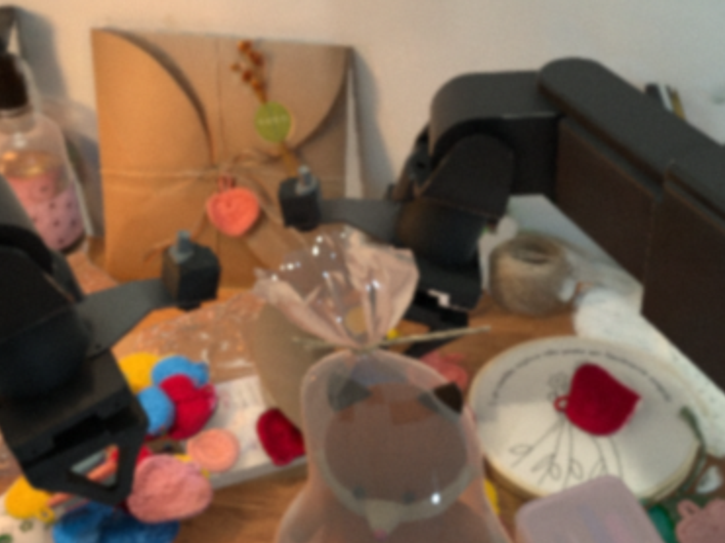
From where this photo was taken, how far away is the translucent plastic bag at (389, 512)? Tell me briefly.
It's about 47.3 cm away.

Not the pixel distance, the real one: how far is the translucent plastic bag at (389, 512) from the point at (446, 315)? Tell me briefly.
Just about 22.3 cm.

Quick check: how far is the point at (290, 204) from the point at (77, 241)? Tell me briefly.
Roughly 29.1 cm in a straight line.

Need to know if the point at (446, 315) is further from the camera than the point at (77, 241). Answer yes or no.
No

